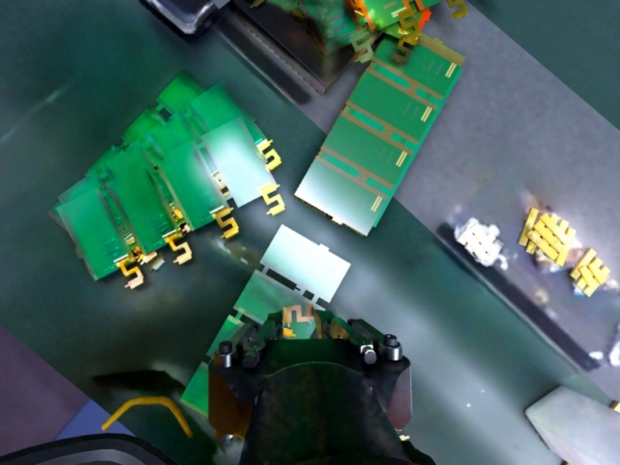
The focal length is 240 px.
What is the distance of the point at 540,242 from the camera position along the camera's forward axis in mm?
257

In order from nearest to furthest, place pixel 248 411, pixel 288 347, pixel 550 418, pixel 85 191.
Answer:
pixel 248 411 → pixel 288 347 → pixel 85 191 → pixel 550 418

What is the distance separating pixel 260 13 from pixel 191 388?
36.5 cm

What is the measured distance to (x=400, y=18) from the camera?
0.230 m

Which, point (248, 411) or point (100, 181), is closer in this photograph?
point (248, 411)

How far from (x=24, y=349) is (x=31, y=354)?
3.8 centimetres

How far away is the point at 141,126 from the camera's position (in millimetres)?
223

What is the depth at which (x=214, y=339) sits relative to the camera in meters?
0.223

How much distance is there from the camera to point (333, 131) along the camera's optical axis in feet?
0.757

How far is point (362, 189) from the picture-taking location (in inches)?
9.11

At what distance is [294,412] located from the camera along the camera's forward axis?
0.061 meters

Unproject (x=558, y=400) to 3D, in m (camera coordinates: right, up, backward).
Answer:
(0.234, -0.160, -0.245)

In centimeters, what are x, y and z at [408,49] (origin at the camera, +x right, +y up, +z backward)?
(9.1, 17.4, -23.4)

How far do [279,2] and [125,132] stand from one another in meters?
0.196

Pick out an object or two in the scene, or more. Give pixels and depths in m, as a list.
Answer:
- green circuit board panel (221, 112): 0.229 m
- connector (298, 310): 0.218 m
- green boards (343, 20): 0.224 m

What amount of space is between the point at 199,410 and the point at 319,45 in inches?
14.27

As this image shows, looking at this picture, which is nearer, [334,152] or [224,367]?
[224,367]

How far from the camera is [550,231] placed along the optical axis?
0.261 m
